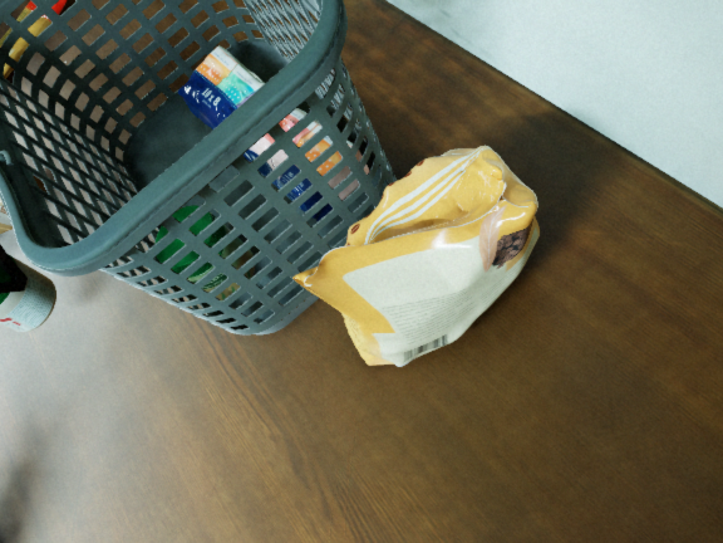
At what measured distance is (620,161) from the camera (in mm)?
716

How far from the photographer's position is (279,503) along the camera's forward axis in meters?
0.70

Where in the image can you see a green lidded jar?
(30, 311)

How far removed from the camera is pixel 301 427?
2.379 ft

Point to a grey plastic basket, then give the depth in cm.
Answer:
(182, 152), 92.2 cm

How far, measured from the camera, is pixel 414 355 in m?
0.67

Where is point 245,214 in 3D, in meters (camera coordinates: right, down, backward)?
(-0.125, -0.061, -0.836)

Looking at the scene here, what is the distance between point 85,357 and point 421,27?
536 millimetres

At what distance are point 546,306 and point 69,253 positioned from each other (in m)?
0.39

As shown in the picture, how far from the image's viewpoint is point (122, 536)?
75.1cm

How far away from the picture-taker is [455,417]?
0.67 metres

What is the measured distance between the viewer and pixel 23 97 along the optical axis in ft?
2.62

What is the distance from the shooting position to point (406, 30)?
35.49 inches

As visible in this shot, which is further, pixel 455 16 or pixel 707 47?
pixel 455 16

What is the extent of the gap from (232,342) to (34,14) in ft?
1.33

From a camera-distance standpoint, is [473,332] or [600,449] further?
[473,332]

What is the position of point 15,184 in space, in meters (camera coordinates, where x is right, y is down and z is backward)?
(-0.276, -0.070, -0.614)

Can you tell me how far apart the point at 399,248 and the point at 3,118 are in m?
0.39

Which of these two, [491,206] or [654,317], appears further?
[654,317]
